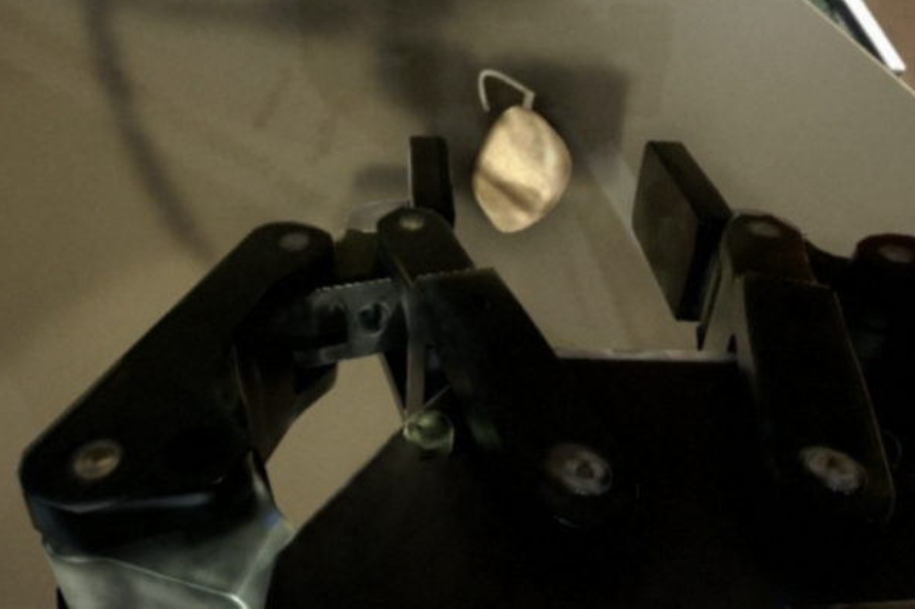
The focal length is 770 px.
Q: How much does the wrist need to advance for the fingertips to be even with the spot at (337, 400)?
A: About 1.5cm.
Q: left or right to line up w/ the spot at (337, 400)?
A: My answer: left.
Q: Which ways, and how much each, should the gripper shift so its fingertips land on the spot at (129, 245)?
A: 10.1cm to the left, 2.8cm down and 1.6cm forward in the gripper frame.
